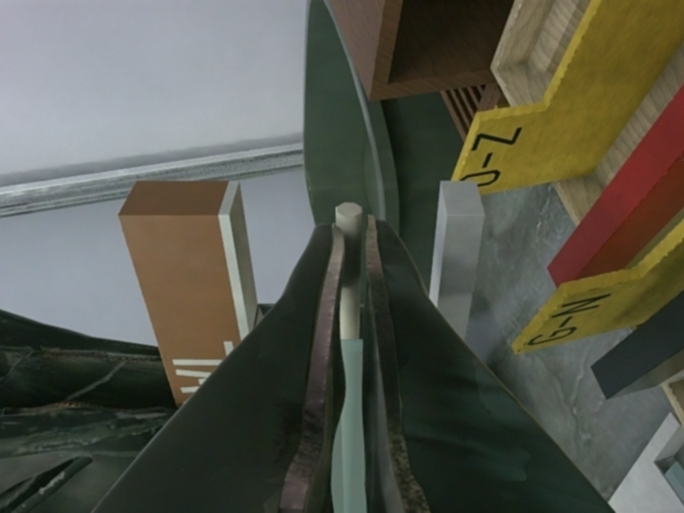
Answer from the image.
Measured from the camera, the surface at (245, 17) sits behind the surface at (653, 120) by 441mm.
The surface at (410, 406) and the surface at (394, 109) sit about 382mm from each other.
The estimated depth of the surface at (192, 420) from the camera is 73mm.
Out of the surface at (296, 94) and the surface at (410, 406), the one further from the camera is the surface at (296, 94).
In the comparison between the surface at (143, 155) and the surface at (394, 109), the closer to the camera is the surface at (394, 109).
